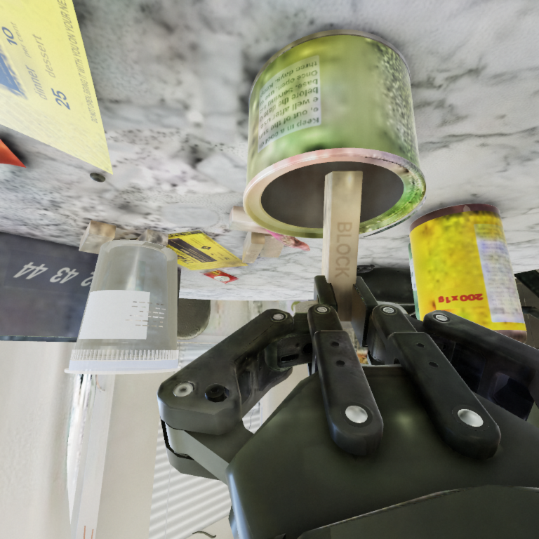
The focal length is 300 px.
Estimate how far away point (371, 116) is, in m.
0.118
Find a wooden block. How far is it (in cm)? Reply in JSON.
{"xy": [335, 189], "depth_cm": 14.3}
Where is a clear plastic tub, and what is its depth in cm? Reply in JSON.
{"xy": [127, 315], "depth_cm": 30.4}
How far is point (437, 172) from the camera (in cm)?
23.0
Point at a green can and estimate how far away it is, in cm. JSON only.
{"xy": [325, 87], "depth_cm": 12.1}
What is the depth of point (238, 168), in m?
0.226
